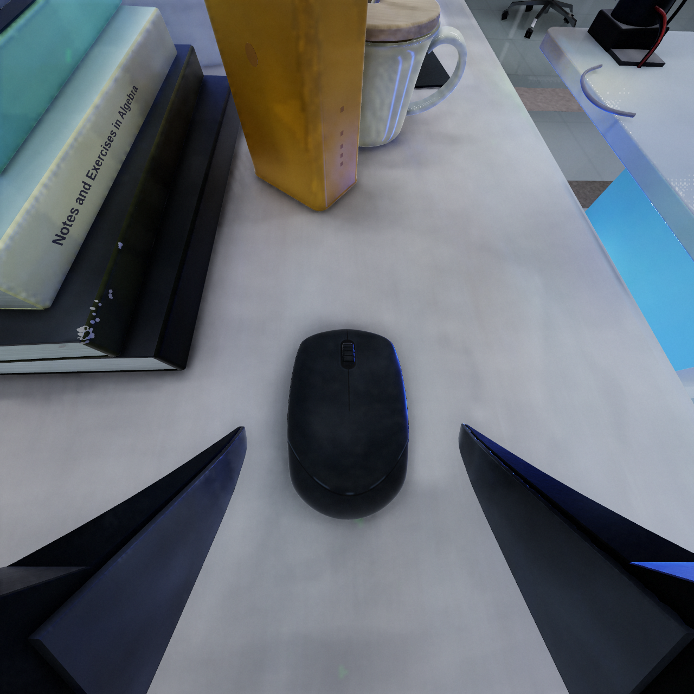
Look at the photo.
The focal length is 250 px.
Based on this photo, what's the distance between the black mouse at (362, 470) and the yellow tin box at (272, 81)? Roughly 217 mm.
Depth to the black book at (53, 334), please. Looks like 108 mm.
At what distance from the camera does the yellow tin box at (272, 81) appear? Maybe 143 mm.
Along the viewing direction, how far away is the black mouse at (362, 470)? Somewhere near 104 mm.
